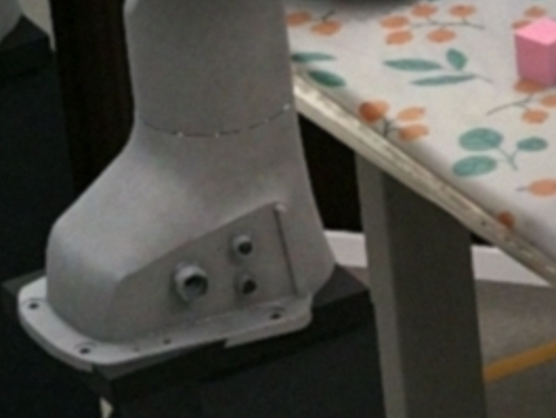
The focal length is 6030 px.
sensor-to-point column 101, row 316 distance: 4.1 m.
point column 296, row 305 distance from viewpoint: 4.1 m.
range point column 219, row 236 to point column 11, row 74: 0.5 m.
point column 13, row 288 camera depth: 4.2 m.
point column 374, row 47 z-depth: 4.5 m.
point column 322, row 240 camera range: 4.2 m.
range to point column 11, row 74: 4.6 m.
